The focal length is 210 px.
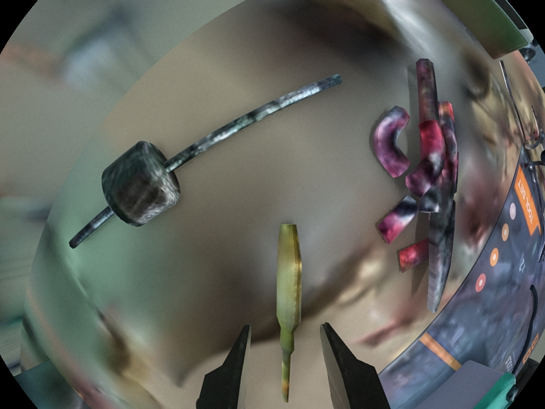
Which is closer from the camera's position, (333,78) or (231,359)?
(231,359)

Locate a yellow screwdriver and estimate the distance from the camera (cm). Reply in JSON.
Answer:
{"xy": [287, 268], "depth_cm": 9.9}

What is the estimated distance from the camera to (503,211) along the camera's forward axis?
0.106 meters

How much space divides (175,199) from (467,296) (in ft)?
0.681

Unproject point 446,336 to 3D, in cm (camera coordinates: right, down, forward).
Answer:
(13.3, 10.1, 10.3)

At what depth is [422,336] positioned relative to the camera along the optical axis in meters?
0.104

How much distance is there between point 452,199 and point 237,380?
0.135m

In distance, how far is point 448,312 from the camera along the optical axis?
104 millimetres

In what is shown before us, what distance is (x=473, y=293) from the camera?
0.104 m

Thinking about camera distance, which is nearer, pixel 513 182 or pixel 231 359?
pixel 231 359

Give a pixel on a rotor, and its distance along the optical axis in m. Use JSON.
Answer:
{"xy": [143, 191], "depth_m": 0.080}

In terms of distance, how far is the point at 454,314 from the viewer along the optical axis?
0.104 m

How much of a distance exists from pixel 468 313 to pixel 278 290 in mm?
159

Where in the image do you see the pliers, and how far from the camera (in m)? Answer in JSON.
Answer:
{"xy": [437, 125], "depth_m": 0.087}

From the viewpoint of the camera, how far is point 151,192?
0.081m

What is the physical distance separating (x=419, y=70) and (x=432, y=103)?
0.094 ft

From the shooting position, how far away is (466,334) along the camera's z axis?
0.103m

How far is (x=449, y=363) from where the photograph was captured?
102 mm

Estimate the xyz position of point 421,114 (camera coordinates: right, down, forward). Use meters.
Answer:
(0.090, -0.055, 0.100)
